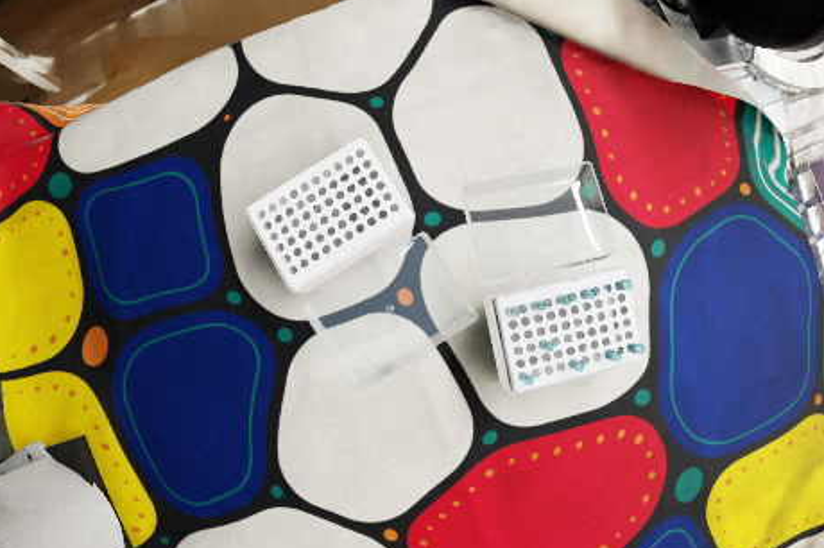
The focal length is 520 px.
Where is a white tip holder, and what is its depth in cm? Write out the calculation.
Pixel: (382, 305)
Edges: (300, 170), (420, 360)
Size in the image = √((420 - 300)² + (360 - 170)²) = 225 px
Actual size ≈ 18.5 cm
Distance = focal length × actual size / size in the image = 520 × 18.5 / 225 = 42.8 cm
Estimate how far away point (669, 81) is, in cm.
49.0
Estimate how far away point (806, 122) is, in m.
0.491
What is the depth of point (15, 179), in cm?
45.6
